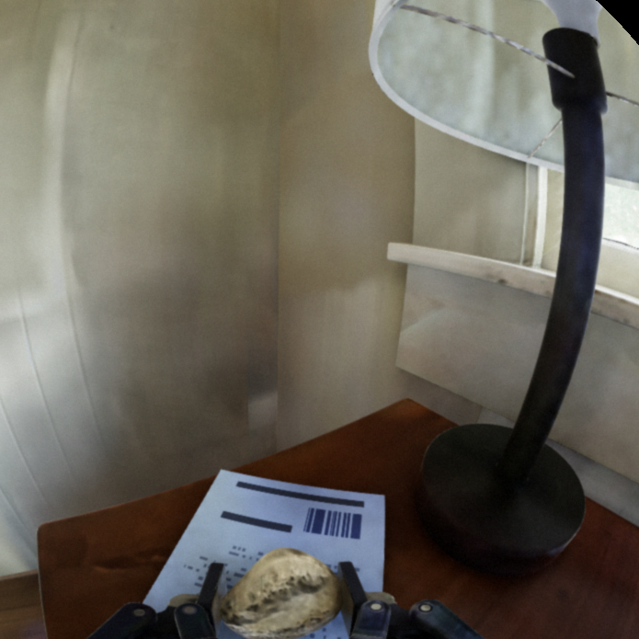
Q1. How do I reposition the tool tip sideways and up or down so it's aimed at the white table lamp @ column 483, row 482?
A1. Right: 150 millimeters; up: 23 millimeters

